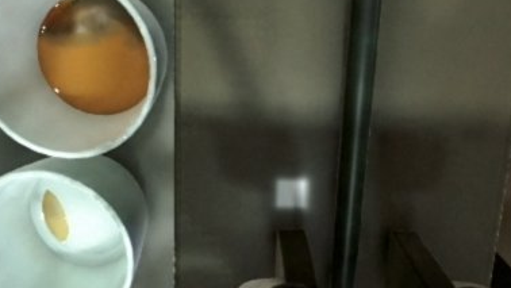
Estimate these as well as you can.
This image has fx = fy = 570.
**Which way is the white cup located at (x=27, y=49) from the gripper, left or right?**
left

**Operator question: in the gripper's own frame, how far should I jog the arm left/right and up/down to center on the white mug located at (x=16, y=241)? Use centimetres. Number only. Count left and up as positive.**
[+16.2, -6.3]

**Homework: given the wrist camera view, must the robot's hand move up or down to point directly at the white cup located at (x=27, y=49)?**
up

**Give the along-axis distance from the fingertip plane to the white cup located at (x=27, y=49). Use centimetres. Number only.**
16.5

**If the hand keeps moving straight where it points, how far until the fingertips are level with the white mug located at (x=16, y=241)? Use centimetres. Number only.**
16.1

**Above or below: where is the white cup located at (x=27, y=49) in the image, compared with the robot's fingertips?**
above

